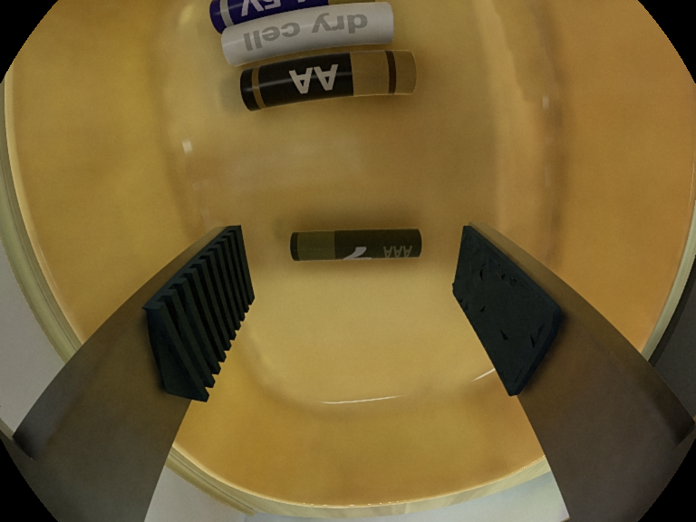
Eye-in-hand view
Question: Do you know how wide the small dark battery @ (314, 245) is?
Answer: 0.010 metres or so.

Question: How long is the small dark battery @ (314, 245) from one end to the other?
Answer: Around 0.044 metres, longest side.

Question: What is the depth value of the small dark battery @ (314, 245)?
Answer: 0.086 metres.

